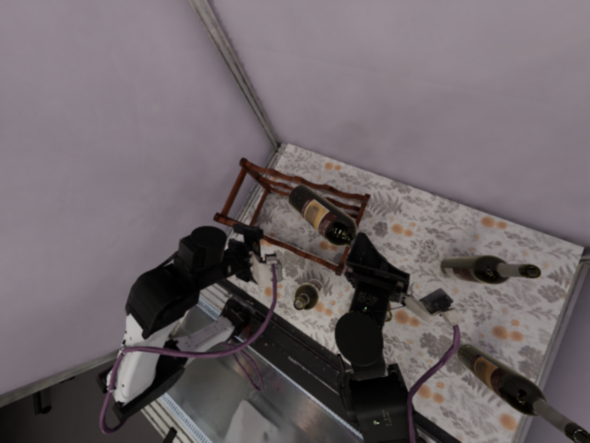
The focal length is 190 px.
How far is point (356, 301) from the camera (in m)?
0.314
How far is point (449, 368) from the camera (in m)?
0.602
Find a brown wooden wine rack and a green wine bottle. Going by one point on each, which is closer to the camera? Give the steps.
Brown wooden wine rack: at (245, 167), depth ≈ 64.6 cm
Green wine bottle: at (319, 207), depth ≈ 43.8 cm
Compare the depths: 43.8 < 64.6
Closer to the camera: green wine bottle
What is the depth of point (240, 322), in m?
0.649
